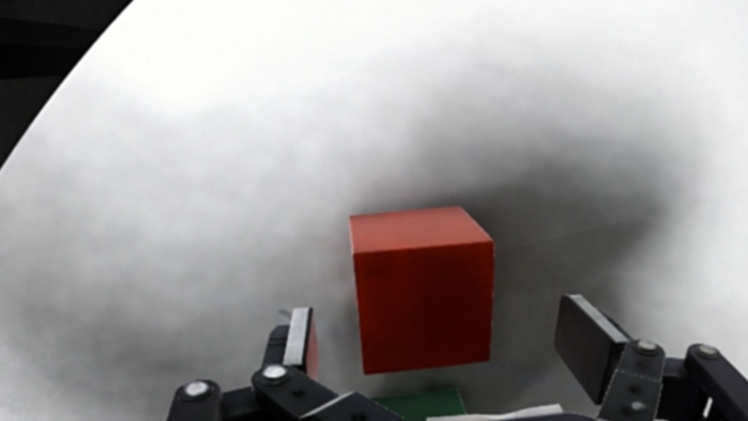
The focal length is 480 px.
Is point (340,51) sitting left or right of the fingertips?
Left for point (340,51).
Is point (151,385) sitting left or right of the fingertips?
Left for point (151,385).
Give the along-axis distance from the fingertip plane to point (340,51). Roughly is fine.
5 centimeters along the approach axis.
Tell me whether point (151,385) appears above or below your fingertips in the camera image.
Point (151,385) appears below the fingertips in the camera image.
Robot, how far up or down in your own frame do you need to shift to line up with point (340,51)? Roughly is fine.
Nudge it 9 centimeters up.
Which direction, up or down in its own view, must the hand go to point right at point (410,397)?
It has to go down to point at point (410,397).
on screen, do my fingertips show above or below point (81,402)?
In the photo, the fingertips are above point (81,402).
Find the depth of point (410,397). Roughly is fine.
The camera is 24 centimeters from point (410,397).
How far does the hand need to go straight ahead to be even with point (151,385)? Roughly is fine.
5 centimeters from the fingertips.
